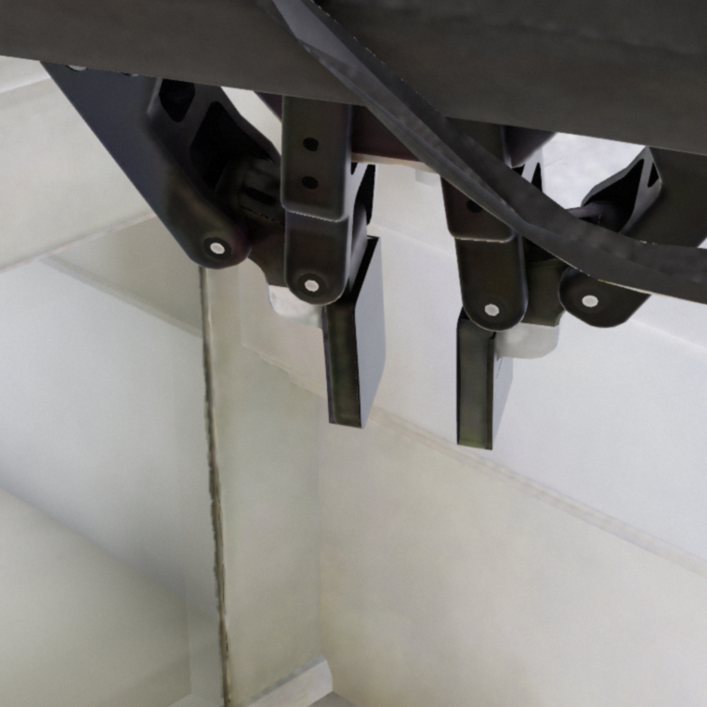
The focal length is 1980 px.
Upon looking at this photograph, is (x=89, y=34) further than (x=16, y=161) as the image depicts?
No

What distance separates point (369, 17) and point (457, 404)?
18.4 cm

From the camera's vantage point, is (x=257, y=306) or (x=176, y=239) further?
(x=257, y=306)

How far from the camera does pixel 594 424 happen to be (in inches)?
20.76

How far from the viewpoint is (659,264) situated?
184mm

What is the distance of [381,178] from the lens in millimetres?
589

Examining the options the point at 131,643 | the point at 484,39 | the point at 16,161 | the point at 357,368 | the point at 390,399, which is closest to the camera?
the point at 484,39

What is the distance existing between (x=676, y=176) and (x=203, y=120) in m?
0.099

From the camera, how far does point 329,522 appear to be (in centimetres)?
68.3

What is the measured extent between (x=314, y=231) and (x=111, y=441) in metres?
0.250

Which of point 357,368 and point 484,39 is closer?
point 484,39

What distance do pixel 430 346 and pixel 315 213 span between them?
0.683 feet

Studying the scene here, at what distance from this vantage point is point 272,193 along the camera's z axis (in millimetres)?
381

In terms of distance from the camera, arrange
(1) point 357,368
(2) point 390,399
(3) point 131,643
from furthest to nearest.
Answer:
(3) point 131,643 > (2) point 390,399 > (1) point 357,368

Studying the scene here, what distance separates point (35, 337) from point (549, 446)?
5.92 inches

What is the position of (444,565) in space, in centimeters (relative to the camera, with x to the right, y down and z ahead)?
(3.0, 6.9, 64.6)

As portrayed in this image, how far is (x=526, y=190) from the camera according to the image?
195mm

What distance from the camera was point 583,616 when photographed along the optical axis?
1.989 feet

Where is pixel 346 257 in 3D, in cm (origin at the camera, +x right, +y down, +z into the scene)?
(-0.1, -1.8, 37.3)

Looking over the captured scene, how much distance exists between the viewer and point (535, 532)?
23.98 inches

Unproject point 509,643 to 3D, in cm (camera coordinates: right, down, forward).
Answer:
(5.0, 9.3, 63.6)

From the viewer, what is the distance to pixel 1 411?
0.568 meters

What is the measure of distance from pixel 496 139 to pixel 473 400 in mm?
74
